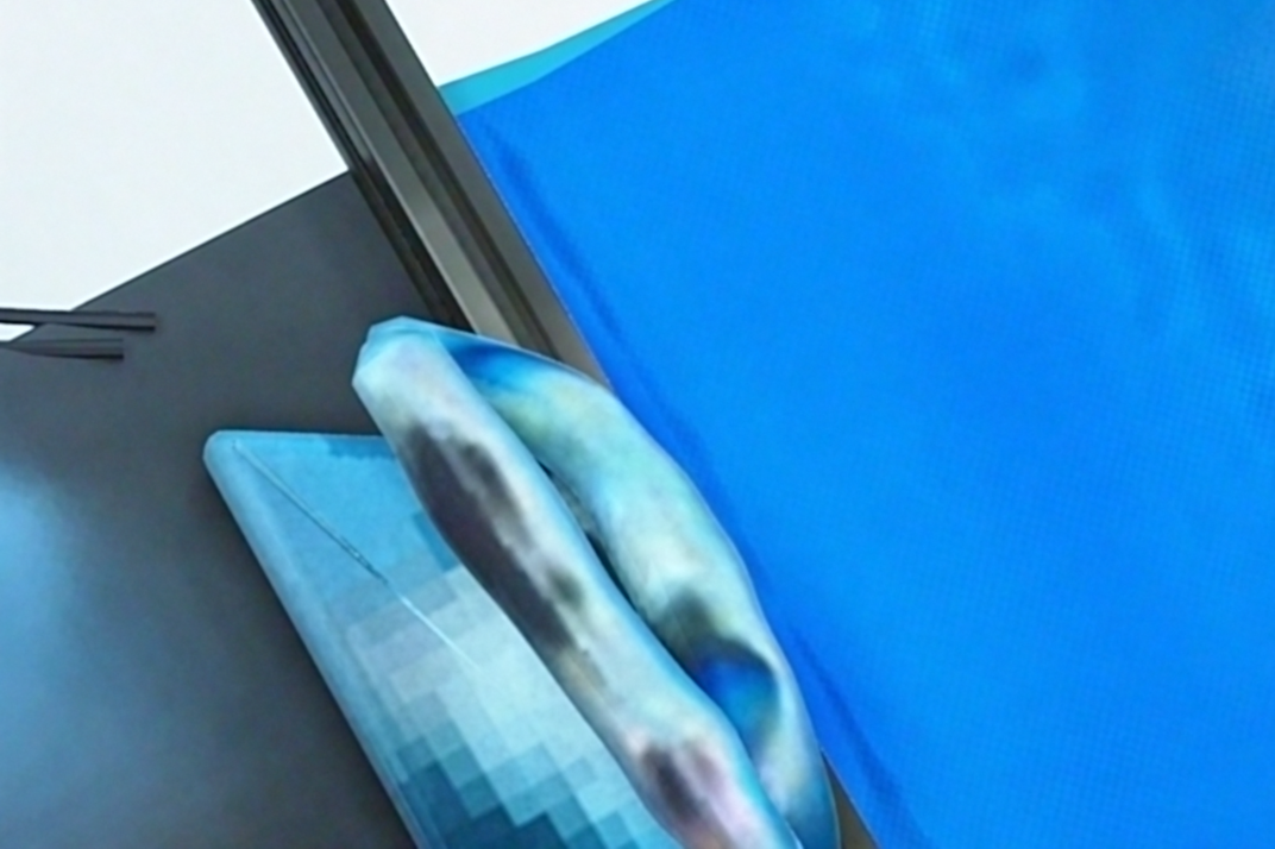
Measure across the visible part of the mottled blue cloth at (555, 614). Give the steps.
Physical span ~ 8.5 cm
Endpoints: (352, 728), (719, 524)
Span in pixels = sqrt((719 - 352)**2 + (728 - 524)**2) = 420 px
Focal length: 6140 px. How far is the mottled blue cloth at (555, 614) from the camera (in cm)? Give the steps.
Depth = focal length * physical span / span in pixels = 6140 * 8.5 / 420 = 124.3 cm
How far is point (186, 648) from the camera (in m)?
1.215
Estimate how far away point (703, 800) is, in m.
1.148
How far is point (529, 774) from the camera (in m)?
1.201
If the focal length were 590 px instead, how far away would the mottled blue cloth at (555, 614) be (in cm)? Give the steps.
Depth = focal length * physical span / span in pixels = 590 * 8.5 / 420 = 11.9 cm
